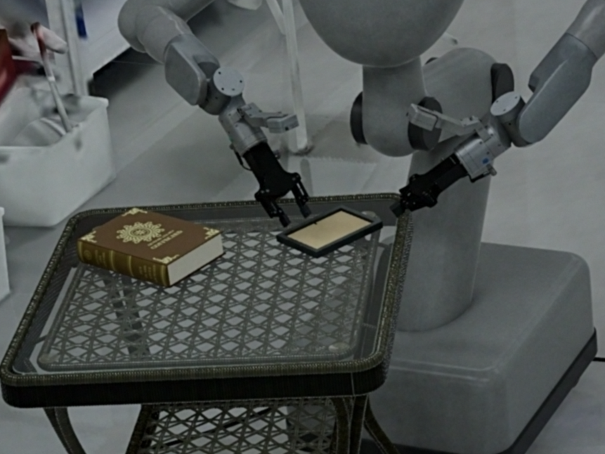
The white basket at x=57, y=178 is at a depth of 587 centimetres.
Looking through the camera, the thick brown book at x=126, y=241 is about 412 centimetres away.
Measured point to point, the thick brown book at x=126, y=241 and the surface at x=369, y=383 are 61 centimetres apart.
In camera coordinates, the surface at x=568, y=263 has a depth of 478 centimetres.
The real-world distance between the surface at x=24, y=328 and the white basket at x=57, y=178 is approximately 194 centimetres.
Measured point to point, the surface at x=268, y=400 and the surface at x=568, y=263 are 80 centimetres apart.
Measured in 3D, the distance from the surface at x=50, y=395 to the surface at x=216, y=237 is 47 centimetres.
